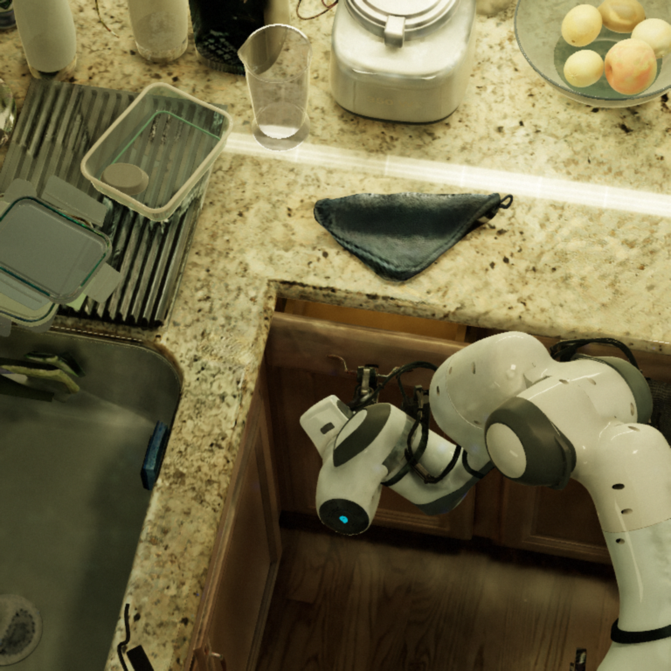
What's the range from the camera to the clear food container near <132, 118>? Roughly is fine.
10 feet
Tell me if the point at <632, 81> is nearer to the camera than 20 feet.
yes
Depth estimate for the grey lid near <68, 262>, please. Roughly is fine.
10 feet
So how far is the yellow lemon near <585, 61> from the grey lid near <68, 262>? Roughly is fine.
3 feet
does the clear plastic container near <279, 79> exceed 13 feet in distance from the camera
no
